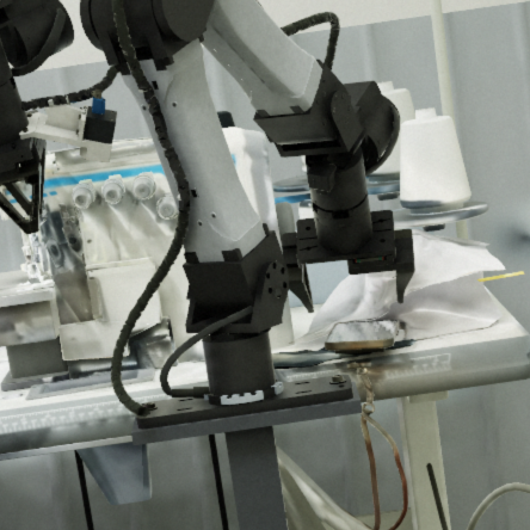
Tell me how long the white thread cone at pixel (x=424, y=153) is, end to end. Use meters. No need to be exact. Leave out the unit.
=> 0.1
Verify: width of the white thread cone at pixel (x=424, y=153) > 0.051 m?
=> Yes
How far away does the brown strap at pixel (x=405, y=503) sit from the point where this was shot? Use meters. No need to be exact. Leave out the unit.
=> 1.8
